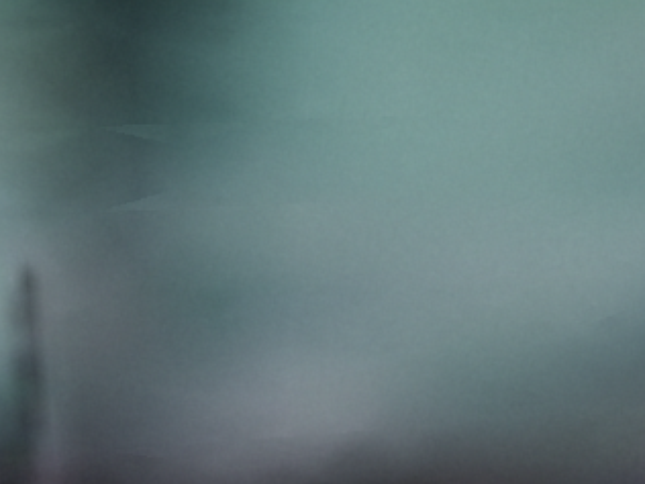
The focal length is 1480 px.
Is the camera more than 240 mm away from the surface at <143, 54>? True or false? True.
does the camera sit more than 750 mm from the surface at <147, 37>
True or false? False.
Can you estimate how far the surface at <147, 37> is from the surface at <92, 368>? 183 mm.
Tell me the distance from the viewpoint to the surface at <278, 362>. 719 mm.
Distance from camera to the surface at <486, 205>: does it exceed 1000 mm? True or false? False.
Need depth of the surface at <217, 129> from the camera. 625 mm.
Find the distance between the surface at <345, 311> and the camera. 704 mm.
